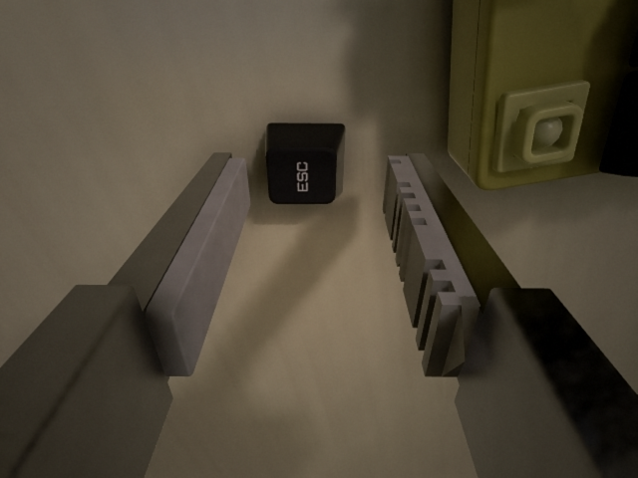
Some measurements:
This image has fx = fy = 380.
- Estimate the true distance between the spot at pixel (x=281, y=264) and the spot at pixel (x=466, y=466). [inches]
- 5.6 inches
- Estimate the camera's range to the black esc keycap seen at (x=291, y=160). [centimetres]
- 8.2 centimetres
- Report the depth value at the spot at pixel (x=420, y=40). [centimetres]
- 7.8 centimetres
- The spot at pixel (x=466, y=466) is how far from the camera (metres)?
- 0.176 metres
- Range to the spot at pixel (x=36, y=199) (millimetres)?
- 99 millimetres
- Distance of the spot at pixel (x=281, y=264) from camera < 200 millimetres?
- yes
